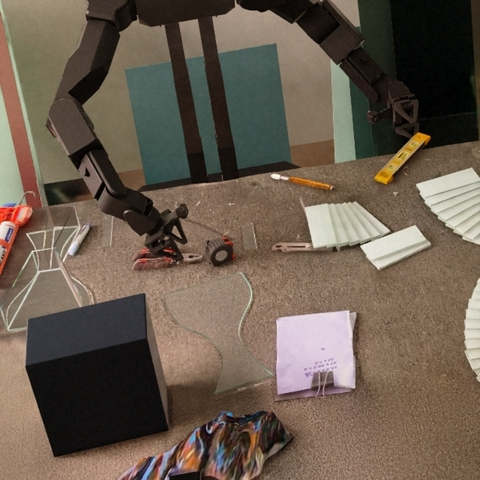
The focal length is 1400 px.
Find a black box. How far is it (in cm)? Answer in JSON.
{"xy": [75, 391], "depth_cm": 302.4}
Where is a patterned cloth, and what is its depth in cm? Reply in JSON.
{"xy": [231, 453], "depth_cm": 305.6}
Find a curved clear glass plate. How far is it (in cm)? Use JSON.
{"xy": [231, 301], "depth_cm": 344.7}
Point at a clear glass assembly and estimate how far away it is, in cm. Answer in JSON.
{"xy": [37, 277], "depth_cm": 360.3}
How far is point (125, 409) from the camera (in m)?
3.088
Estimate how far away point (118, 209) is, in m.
3.460
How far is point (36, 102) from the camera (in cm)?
489.2
